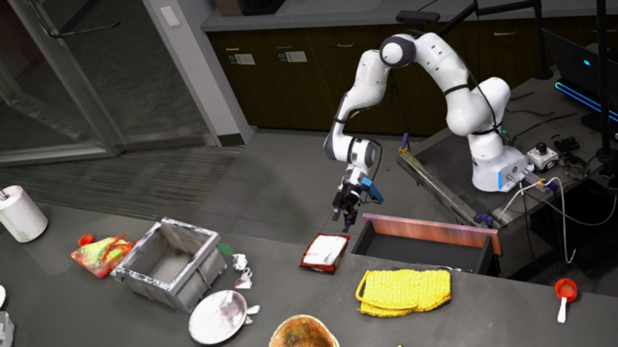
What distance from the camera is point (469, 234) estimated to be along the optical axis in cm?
223.7

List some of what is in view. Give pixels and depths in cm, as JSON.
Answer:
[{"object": "yellow cloth", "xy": [381, 285], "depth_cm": 208.3}, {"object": "red cup", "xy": [561, 287], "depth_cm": 187.9}, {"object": "white plate", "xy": [213, 315], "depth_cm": 222.8}, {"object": "grey bin", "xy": [172, 252], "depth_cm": 254.8}]

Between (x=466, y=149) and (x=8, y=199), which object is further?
(x=8, y=199)

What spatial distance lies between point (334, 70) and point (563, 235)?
1650 mm

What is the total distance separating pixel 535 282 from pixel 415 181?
98.4cm

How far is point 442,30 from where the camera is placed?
2533 mm

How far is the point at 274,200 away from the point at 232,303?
1835 millimetres

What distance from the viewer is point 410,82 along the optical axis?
3.690 metres

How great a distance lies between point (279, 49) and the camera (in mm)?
3953

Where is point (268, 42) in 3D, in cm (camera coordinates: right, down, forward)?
(-24.8, -79.8, 395.4)

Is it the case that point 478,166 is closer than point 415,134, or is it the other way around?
point 478,166

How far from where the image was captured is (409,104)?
3809 millimetres

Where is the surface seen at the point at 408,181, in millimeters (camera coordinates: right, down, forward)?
(583, 44, 3795)

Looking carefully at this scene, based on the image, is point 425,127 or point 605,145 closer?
point 605,145

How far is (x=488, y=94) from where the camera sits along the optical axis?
212.5 centimetres

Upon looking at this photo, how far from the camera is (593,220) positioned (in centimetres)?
291.7

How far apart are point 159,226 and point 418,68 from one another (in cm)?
179.2

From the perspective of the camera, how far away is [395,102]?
3843 mm
